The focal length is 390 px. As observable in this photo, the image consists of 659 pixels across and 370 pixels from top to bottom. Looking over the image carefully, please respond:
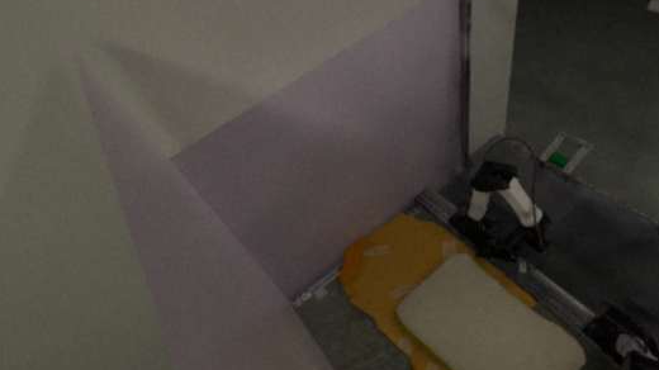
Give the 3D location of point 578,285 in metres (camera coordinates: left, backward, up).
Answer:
(-0.892, -1.343, -0.359)

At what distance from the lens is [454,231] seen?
5.337 feet

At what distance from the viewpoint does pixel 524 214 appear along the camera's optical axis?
1.258m

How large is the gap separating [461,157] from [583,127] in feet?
4.986

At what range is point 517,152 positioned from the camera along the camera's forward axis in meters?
1.782

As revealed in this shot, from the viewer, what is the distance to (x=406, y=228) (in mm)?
1685

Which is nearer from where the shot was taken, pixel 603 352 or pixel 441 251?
pixel 603 352

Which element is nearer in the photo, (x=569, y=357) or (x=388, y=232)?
(x=569, y=357)

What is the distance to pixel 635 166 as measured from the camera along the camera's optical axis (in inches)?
94.72

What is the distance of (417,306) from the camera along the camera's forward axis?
4.513 feet

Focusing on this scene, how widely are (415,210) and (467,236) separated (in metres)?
0.266

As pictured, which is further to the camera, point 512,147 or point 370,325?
point 512,147

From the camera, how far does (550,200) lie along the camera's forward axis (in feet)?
5.184

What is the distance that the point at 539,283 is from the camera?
1389mm

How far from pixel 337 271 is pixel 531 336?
0.772 m

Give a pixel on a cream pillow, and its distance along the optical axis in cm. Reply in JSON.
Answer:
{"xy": [487, 328], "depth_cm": 124.3}

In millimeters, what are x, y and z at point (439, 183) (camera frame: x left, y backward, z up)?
(-520, -1794, 9)

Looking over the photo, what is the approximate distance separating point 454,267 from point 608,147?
1.893 metres
